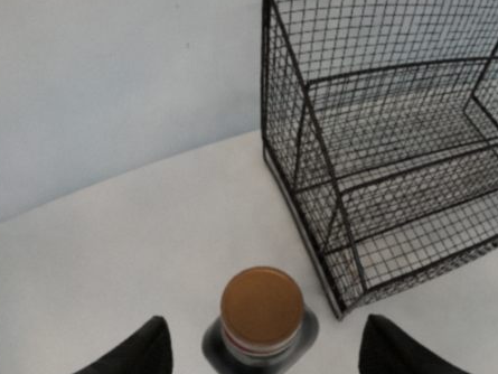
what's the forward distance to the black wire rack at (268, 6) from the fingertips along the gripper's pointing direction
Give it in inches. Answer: Looks like 8.4 inches.
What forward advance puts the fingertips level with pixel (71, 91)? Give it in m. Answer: Estimated 0.244 metres.
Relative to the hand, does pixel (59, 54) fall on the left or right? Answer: left
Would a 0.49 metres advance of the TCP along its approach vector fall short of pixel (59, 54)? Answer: no
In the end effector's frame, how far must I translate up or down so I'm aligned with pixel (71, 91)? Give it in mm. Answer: For the arm to point straight at pixel (71, 91), its up/down shift in the gripper frame is 108 millimetres up.
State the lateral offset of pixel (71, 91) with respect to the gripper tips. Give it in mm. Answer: Should be 193 millimetres to the left.
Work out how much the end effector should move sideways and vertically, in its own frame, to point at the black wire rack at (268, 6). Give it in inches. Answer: Go 0.2 inches to the right and 6.7 inches up.
